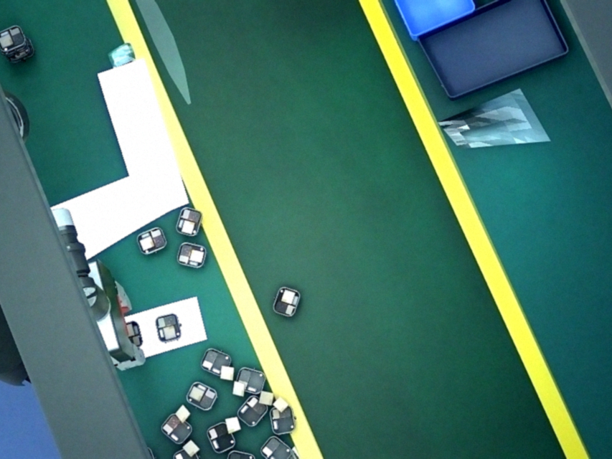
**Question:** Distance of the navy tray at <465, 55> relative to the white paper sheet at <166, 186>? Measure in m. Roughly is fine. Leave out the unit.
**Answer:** 0.5

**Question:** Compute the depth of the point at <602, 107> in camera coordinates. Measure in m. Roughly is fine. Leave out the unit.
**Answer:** 3.2

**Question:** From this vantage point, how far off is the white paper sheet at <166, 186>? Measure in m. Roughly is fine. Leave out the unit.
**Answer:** 3.3

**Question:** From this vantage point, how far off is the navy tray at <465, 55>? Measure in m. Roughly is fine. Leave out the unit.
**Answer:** 3.3

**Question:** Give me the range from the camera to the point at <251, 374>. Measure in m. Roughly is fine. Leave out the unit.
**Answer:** 3.2

